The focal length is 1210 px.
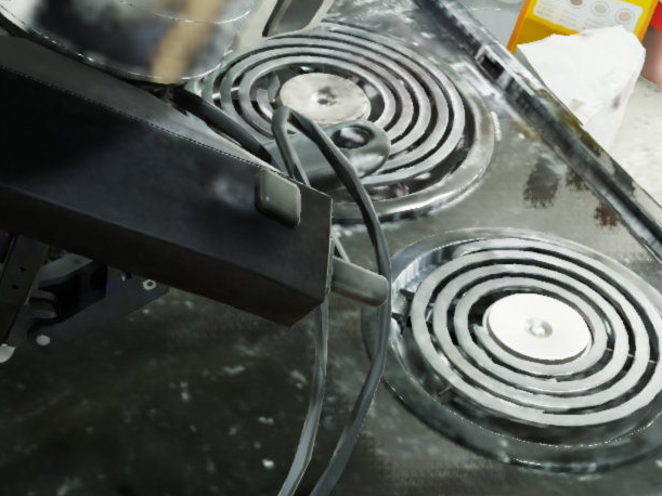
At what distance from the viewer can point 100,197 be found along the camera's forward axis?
1.019ft

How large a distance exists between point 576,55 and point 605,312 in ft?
0.926

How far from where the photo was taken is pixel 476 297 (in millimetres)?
671

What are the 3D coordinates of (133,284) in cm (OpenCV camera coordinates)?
(-7.1, 1.3, 43.7)

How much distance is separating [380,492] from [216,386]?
102 mm

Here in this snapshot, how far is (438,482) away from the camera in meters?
0.579

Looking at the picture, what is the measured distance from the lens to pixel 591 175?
793 mm

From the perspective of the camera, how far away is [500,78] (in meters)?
0.871

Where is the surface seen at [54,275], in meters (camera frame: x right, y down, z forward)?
(-0.111, 0.011, 0.489)

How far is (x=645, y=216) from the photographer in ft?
2.480

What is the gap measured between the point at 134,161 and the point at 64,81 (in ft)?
0.093

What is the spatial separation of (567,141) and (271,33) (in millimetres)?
445

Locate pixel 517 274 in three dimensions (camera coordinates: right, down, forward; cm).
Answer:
(10.7, 1.5, 69.5)

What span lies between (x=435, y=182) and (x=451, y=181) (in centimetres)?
3.9

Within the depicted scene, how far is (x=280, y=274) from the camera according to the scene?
0.328 metres

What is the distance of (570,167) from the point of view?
2.638 feet

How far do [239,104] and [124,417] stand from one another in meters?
0.271

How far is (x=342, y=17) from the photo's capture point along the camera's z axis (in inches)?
36.03
